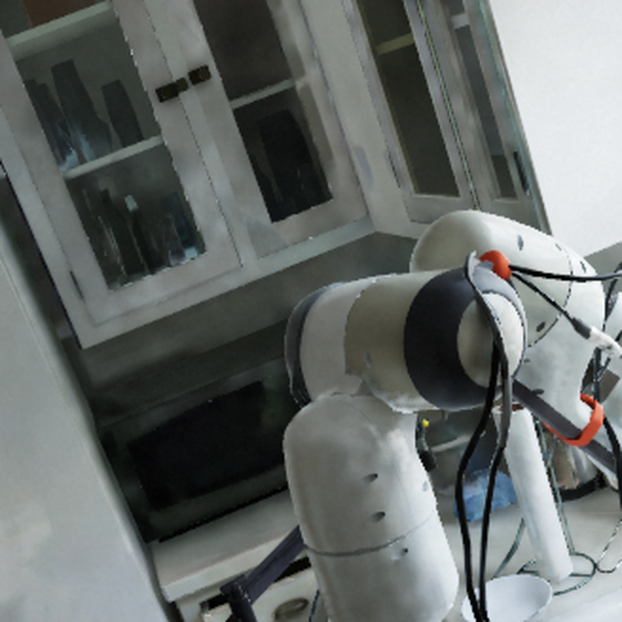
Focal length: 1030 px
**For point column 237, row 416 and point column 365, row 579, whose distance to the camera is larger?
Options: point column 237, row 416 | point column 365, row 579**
point column 237, row 416

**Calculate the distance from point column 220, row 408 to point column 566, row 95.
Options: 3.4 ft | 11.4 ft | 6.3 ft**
3.4 ft

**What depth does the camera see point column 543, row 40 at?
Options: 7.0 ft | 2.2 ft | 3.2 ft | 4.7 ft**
4.7 ft

